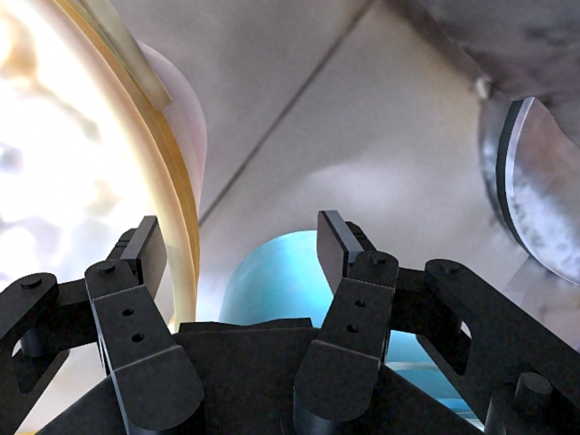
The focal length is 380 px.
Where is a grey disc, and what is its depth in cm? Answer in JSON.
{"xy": [543, 172], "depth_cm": 50.1}
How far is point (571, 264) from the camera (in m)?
0.539
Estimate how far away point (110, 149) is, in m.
0.188
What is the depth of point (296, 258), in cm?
44.7
